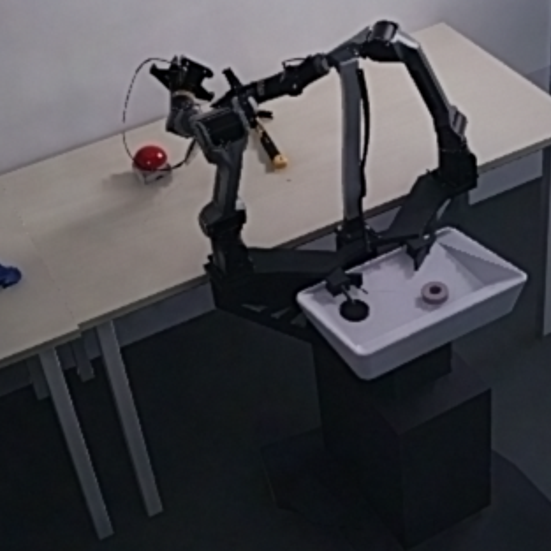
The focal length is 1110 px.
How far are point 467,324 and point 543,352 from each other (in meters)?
1.00

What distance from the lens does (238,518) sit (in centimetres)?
296.5

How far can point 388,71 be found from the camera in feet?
10.40

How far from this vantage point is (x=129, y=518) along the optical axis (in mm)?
3005

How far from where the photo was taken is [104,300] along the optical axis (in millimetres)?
2536

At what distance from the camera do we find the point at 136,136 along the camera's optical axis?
3050 millimetres

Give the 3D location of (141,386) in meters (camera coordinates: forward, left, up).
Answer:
(3.374, 0.404, -0.332)

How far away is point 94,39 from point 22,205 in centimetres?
47.2

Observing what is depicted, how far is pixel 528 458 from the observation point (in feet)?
9.87

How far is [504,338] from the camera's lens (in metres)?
3.35

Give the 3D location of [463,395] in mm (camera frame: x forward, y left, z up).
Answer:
(2541, -429, -271)

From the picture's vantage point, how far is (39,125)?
2944mm

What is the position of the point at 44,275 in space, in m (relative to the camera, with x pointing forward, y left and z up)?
(2.626, 0.545, 0.002)

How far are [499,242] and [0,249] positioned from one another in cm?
172.6

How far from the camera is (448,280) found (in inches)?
98.19

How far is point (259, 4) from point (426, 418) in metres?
1.26
